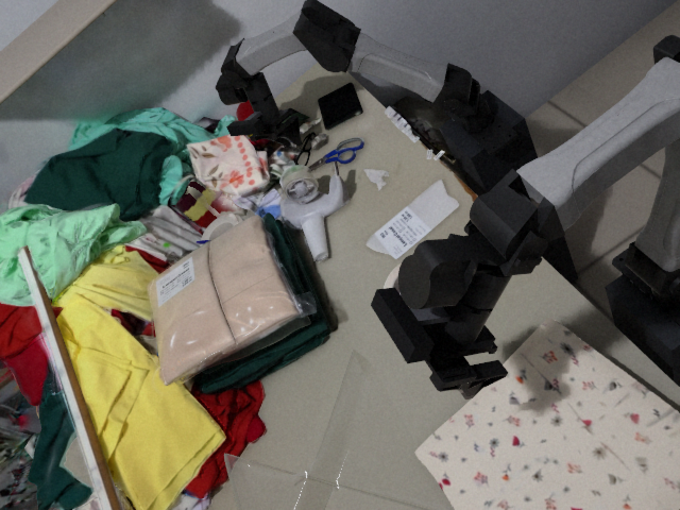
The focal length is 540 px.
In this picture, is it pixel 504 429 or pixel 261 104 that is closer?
pixel 504 429

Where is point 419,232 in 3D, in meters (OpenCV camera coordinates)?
(0.166, -0.048, 1.136)

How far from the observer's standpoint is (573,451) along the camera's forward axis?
736 millimetres

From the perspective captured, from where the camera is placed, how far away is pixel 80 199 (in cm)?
133.3

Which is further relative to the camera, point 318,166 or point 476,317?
point 318,166

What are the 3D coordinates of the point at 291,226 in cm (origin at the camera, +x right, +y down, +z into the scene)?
(-11.7, -6.8, 130.9)

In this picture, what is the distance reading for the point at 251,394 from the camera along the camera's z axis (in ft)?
3.721

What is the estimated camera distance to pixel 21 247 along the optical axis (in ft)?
3.662

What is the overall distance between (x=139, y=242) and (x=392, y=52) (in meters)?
0.691

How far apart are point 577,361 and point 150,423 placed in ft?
2.508

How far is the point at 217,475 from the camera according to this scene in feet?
3.447

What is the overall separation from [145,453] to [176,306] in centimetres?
28.0

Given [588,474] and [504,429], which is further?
[504,429]

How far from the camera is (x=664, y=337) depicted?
81.7 cm

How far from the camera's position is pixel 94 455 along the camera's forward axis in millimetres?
968

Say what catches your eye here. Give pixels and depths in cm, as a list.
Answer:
- white tape dispenser [305,216]: 128.7 cm
- mint green crumpled cloth [85,239]: 112.2 cm
- long wooden stick [79,420]: 98.8 cm
- bagged beige folded sheet [218,299]: 104.1 cm

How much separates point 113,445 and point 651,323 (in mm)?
951

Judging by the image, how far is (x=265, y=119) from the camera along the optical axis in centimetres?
129.0
